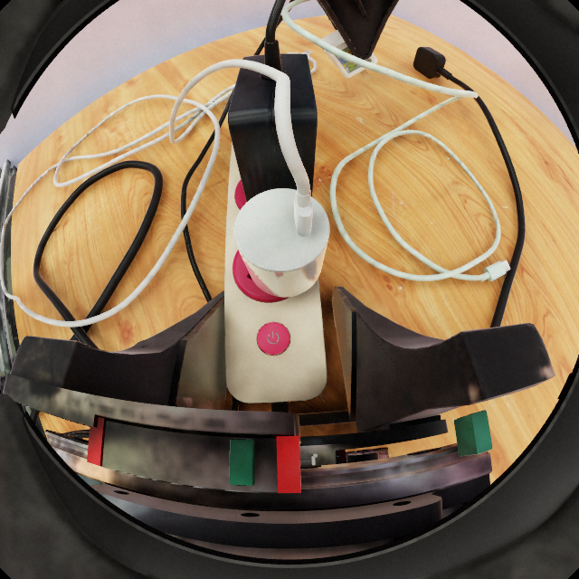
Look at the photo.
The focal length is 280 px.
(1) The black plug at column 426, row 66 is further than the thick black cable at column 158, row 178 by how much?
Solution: about 3.8 cm
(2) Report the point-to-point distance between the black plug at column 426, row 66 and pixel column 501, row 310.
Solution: about 28.6 cm
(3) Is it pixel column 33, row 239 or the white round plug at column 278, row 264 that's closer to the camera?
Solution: the white round plug at column 278, row 264
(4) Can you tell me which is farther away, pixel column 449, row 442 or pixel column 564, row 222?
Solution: pixel column 564, row 222
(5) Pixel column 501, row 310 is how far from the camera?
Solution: about 14.3 cm
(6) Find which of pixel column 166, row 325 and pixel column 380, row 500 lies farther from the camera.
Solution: pixel column 166, row 325
